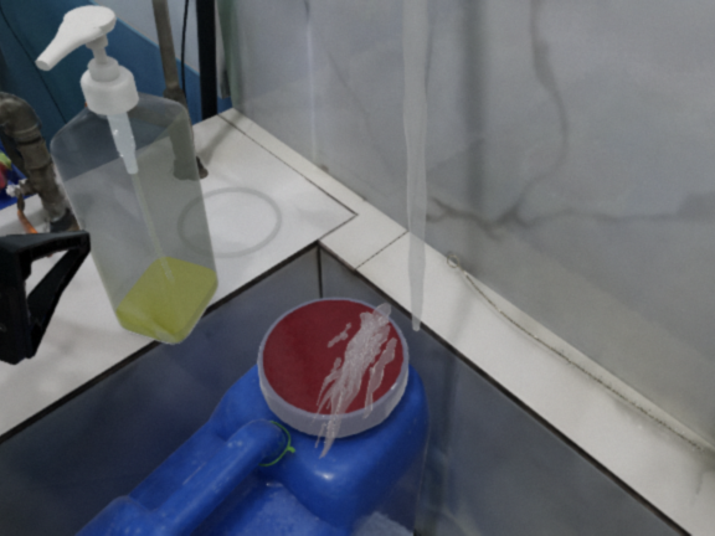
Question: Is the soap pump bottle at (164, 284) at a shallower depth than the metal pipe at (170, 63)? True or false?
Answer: true

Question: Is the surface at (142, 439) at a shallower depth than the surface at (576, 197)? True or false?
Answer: false

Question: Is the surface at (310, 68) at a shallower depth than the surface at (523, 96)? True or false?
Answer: false

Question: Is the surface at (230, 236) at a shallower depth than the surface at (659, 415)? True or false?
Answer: false

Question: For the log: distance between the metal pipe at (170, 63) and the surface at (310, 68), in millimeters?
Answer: approximately 142 mm

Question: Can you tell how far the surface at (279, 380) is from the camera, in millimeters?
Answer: approximately 522 mm

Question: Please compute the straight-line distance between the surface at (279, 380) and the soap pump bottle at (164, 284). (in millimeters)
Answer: approximately 123 mm

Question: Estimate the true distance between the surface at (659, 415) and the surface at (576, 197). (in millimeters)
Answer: approximately 209 mm

